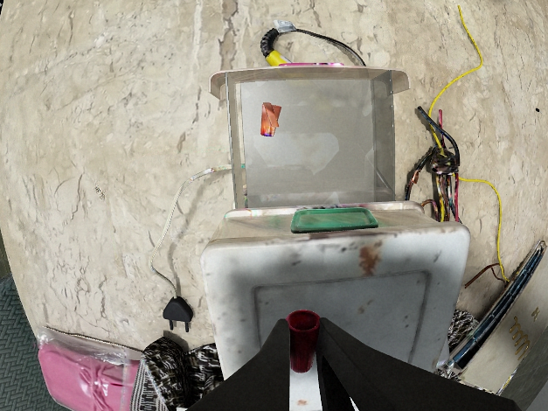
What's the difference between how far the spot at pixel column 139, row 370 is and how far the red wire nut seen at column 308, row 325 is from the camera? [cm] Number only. 14.7
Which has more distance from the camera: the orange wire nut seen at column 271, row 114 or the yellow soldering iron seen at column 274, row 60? yellow soldering iron
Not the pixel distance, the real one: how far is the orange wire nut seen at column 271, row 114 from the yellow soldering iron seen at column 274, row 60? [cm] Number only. 7.7
